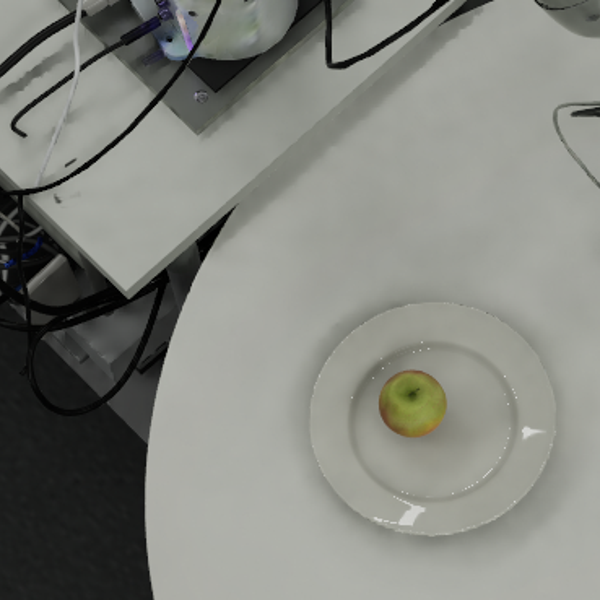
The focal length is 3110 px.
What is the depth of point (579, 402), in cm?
322.8
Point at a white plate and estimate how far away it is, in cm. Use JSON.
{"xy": [452, 483], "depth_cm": 318.8}
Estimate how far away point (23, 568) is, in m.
3.949
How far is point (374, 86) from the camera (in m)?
3.360
